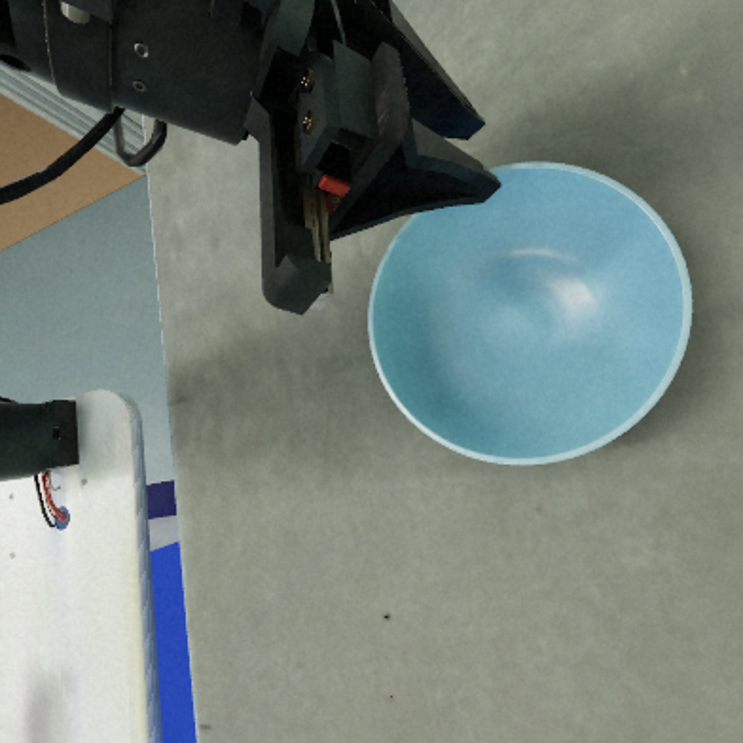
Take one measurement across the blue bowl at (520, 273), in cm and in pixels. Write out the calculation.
Actual size ~ 13.4 cm
Opposite edges: (392, 399), (670, 232)
Size in pixels = sqrt((670 - 392)**2 + (399 - 232)**2) = 324 px
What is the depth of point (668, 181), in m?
0.21
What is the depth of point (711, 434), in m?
0.20
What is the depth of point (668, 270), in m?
0.17
